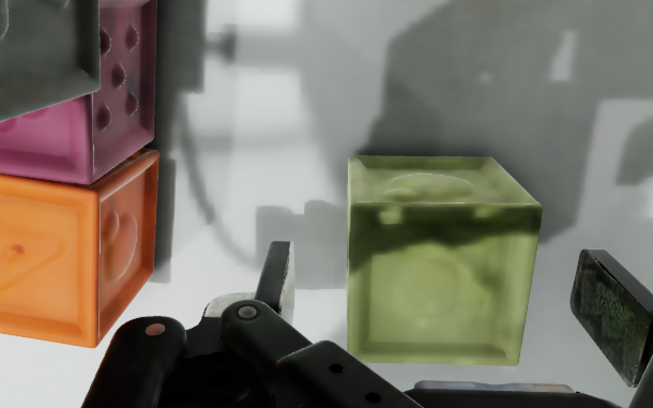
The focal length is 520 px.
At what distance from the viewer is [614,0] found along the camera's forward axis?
0.576 ft

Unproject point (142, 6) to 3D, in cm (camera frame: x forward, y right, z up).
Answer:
(17.4, -6.1, 6.5)

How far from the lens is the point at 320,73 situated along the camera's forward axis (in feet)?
0.613

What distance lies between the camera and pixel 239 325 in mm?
109

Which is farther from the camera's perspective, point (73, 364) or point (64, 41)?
point (73, 364)

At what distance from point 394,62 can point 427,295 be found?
0.082 metres

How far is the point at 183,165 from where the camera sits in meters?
0.200

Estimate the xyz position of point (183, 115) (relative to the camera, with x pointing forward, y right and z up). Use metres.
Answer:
(0.194, -0.053, 0.033)

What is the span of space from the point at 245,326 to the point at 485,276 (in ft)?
0.260

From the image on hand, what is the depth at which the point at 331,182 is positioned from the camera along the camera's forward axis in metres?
0.201

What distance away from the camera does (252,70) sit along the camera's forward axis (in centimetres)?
18.7

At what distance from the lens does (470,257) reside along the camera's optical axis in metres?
0.153

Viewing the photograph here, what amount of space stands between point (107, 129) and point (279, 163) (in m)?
0.063

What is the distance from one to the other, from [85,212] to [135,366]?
68mm

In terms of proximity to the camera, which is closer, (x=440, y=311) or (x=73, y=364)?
(x=440, y=311)

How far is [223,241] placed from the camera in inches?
8.30

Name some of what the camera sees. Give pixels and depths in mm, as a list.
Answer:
- lime green block [464, 217]: 147 mm
